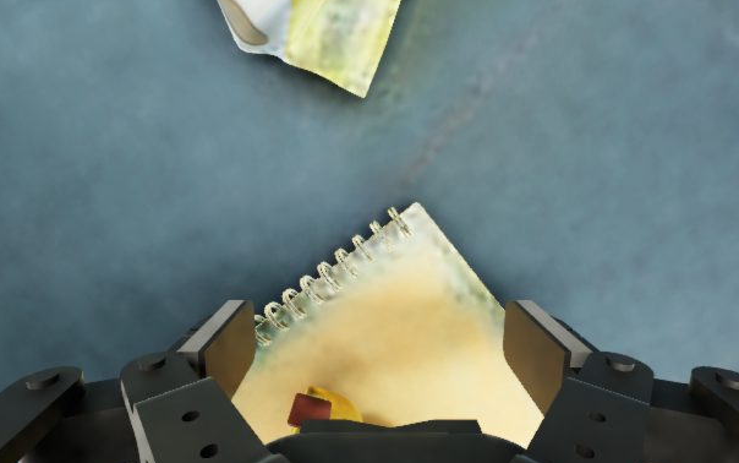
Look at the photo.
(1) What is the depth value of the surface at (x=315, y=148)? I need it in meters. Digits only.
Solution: 0.149
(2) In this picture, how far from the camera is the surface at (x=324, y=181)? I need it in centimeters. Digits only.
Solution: 15.1
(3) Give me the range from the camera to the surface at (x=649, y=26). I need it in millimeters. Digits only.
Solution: 140
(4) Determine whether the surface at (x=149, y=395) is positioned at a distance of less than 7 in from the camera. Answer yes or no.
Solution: yes
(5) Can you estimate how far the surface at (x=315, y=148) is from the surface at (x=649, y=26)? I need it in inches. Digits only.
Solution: 5.3
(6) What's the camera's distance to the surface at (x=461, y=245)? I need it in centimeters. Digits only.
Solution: 15.6
